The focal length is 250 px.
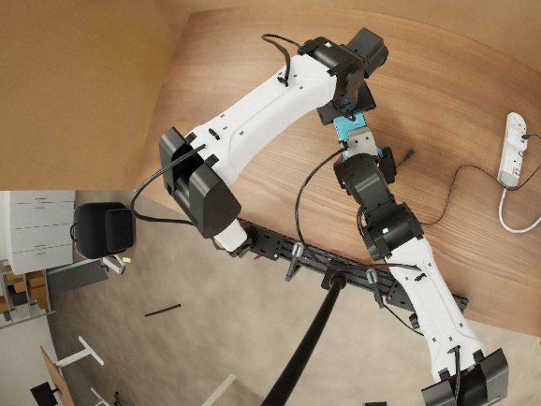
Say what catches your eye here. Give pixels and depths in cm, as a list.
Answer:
- white power strip (512, 171): 42.6 cm
- white charger adapter (519, 143): 38.9 cm

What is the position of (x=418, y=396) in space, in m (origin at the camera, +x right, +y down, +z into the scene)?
(1.025, 1.339, 1.142)

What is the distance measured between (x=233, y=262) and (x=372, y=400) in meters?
1.422

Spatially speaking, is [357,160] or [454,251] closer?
[357,160]

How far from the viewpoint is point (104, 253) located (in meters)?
1.670

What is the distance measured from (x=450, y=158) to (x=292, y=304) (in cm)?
124.3

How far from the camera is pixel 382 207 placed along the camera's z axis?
339 millimetres

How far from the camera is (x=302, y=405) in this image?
1.448 meters

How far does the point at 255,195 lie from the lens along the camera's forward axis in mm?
712

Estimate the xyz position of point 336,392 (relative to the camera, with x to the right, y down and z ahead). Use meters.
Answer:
(0.460, 1.330, 1.358)

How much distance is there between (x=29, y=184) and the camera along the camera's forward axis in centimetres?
48.3

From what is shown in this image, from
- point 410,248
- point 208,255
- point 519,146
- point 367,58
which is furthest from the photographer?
point 208,255

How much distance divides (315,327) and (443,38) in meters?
0.814

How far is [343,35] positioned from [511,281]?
86.8 centimetres

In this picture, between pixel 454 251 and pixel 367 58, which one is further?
pixel 454 251

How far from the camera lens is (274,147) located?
2.253 ft

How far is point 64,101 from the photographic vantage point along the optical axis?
51.3 cm

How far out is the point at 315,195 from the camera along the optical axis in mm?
650
